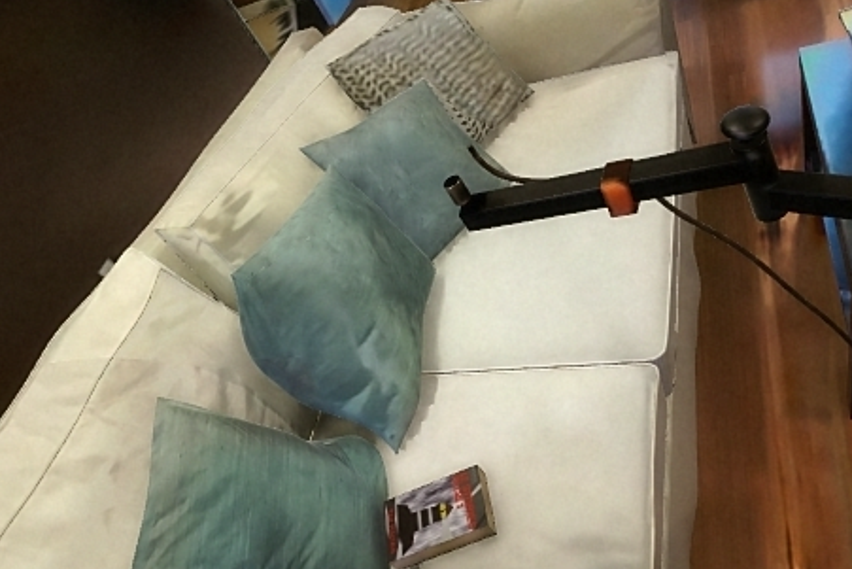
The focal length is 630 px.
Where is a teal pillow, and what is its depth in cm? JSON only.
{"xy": [335, 284], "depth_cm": 108.8}
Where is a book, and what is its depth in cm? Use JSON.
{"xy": [450, 528], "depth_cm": 94.5}
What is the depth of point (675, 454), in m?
1.146
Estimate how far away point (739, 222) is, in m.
1.815
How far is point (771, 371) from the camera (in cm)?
148.4
